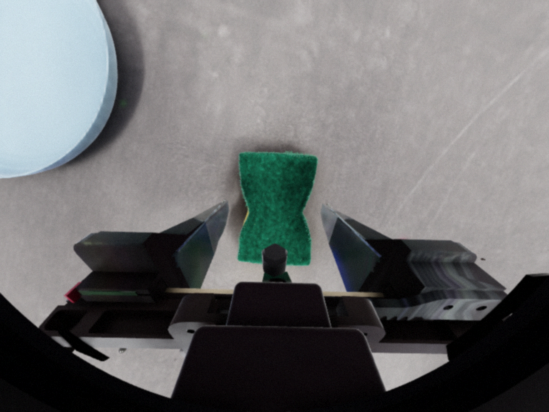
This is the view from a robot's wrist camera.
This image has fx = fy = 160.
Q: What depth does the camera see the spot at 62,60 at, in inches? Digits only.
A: 5.8
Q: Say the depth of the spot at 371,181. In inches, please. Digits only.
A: 6.4
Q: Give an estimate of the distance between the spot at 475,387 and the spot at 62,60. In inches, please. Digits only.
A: 11.3
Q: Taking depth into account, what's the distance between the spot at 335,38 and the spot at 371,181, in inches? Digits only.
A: 5.6
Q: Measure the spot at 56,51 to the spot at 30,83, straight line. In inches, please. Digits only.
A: 1.5
